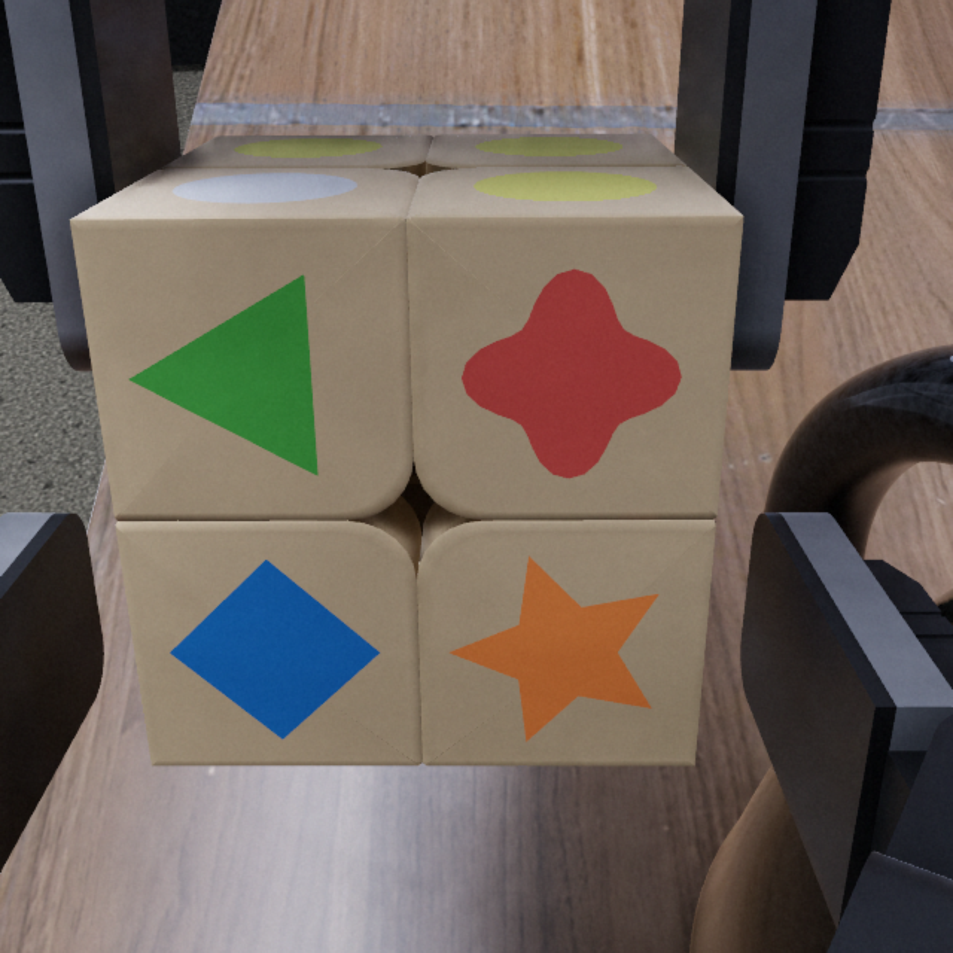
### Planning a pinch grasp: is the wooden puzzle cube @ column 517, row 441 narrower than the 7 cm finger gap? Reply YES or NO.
YES

